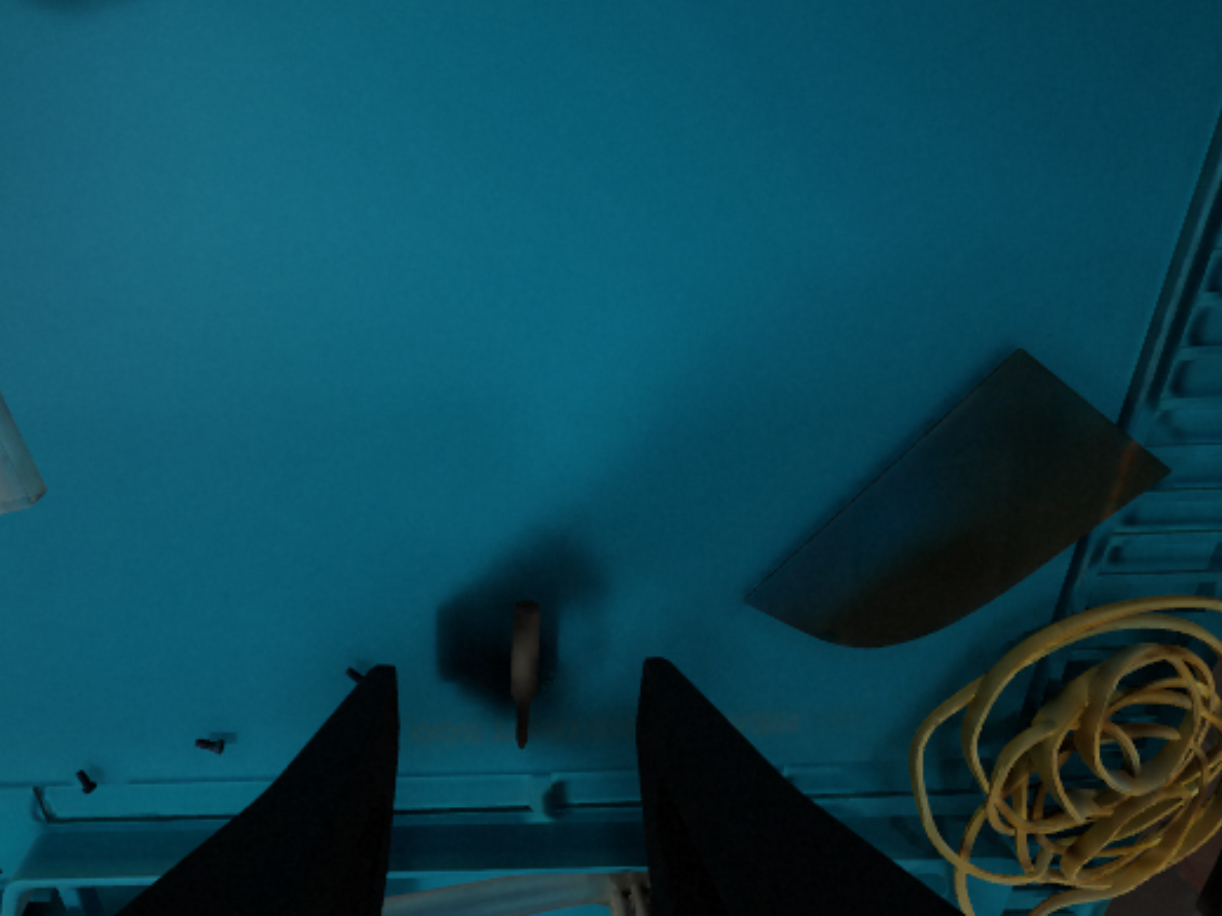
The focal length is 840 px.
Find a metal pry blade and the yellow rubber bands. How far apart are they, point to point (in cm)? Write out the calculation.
Metal pry blade: pixel (975, 507), depth: about 11.1 cm
Yellow rubber bands: pixel (1138, 808), depth: about 12.7 cm
Gap across the image: about 5.7 cm
Depth gap = 12.7 - 11.1 = 1.6 cm
Straight-line distance = sqrt(gap across the image^2 + depth gap^2) = sqrt(5.7^2 + 1.6^2) = 5.9 cm
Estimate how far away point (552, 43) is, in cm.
8.8
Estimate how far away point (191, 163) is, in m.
0.09
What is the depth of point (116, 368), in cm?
10.6
